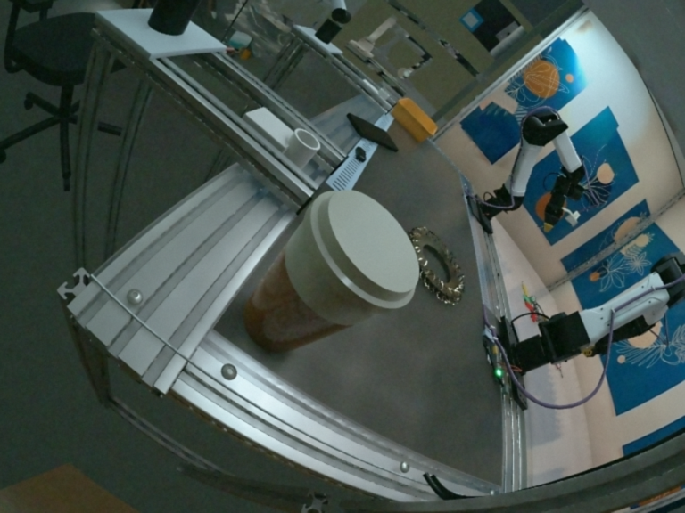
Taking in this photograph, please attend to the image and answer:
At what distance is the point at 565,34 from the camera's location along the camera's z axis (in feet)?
2.424

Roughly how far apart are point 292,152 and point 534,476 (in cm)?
66.1

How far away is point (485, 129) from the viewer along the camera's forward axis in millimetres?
1087

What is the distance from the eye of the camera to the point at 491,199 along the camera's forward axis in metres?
0.934

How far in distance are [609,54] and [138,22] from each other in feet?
4.978

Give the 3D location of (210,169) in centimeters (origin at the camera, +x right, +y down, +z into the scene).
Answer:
(-54.5, -35.8, 114.6)

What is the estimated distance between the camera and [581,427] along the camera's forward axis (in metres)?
0.712

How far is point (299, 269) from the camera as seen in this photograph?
0.163 m

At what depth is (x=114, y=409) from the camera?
0.497 meters

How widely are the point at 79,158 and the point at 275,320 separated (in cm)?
50.3

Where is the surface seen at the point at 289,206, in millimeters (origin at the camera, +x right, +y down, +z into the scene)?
(-58, -55, 327)

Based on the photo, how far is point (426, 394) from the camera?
32.0cm

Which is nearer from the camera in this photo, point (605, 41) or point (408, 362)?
point (408, 362)

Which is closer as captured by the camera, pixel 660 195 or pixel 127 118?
pixel 127 118

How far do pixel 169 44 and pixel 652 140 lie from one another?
174.2 centimetres

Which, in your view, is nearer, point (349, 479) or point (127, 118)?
point (349, 479)

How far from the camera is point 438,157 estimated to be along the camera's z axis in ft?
3.487
